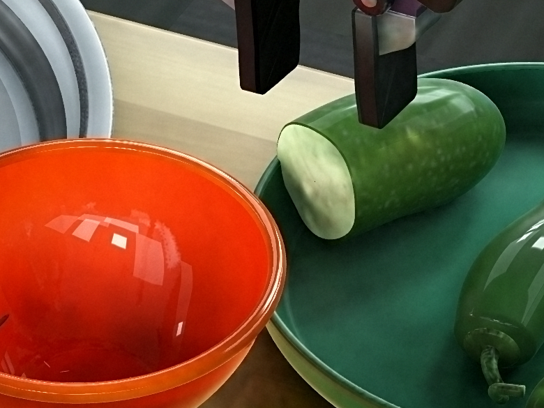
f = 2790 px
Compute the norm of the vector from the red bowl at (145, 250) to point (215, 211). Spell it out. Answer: twenty-eight millimetres
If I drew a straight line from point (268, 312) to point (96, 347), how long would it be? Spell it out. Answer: eighty-one millimetres
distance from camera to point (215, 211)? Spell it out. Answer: eight hundred six millimetres
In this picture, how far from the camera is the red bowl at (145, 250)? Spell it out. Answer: eight hundred twenty-one millimetres
